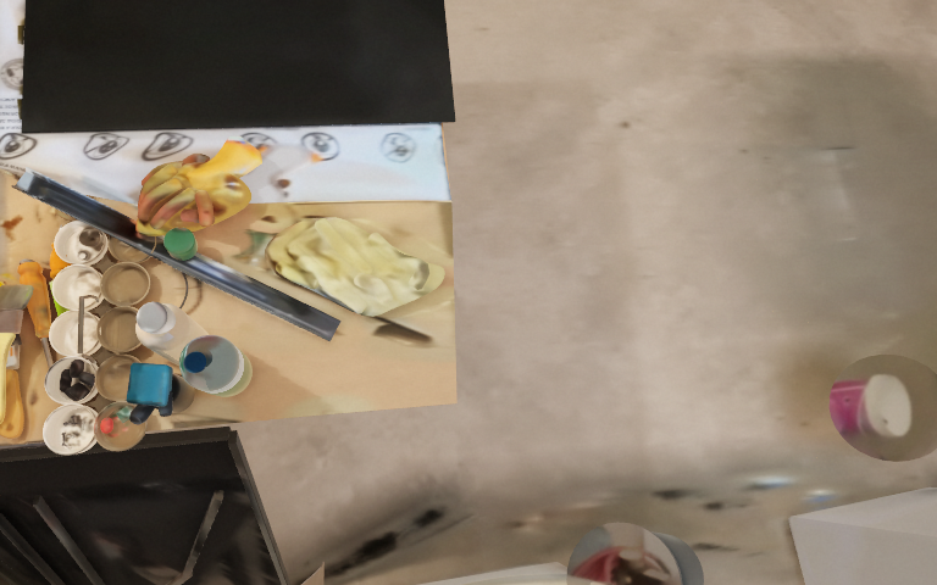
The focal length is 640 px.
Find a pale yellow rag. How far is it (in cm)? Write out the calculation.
Position in the image: (306, 252)
Edge pixels: (279, 231), (419, 298)
Size in pixels = sqrt((419 - 279)**2 + (298 - 231)**2) = 155 px
True size ~ 26.1 cm
Distance from the camera = focal length * true size / size in pixels = 640 * 26.1 / 155 = 107.8 cm
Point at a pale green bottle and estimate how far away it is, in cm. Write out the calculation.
Position in the image: (215, 363)
Edge pixels: (203, 391), (229, 340)
Size in pixels = sqrt((229 - 203)**2 + (391 - 340)**2) = 57 px
True size ~ 7.4 cm
Distance from the camera = focal length * true size / size in pixels = 640 * 7.4 / 57 = 83.1 cm
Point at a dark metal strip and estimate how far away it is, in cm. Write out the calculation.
Position in the image: (280, 306)
Edge pixels: (20, 178), (335, 332)
Size in pixels = sqrt((335 - 20)**2 + (332 - 178)**2) = 351 px
True size ~ 54.7 cm
Distance from the camera = focal length * true size / size in pixels = 640 * 54.7 / 351 = 99.7 cm
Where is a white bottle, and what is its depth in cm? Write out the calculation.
Position in the image: (157, 319)
Edge pixels: (150, 348), (182, 311)
Size in pixels = sqrt((182 - 150)**2 + (348 - 311)**2) = 49 px
True size ~ 6.3 cm
Distance from the camera = focal length * true size / size in pixels = 640 * 6.3 / 49 = 82.3 cm
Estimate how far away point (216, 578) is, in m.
1.642
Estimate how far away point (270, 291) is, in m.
1.057
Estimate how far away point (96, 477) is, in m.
1.204
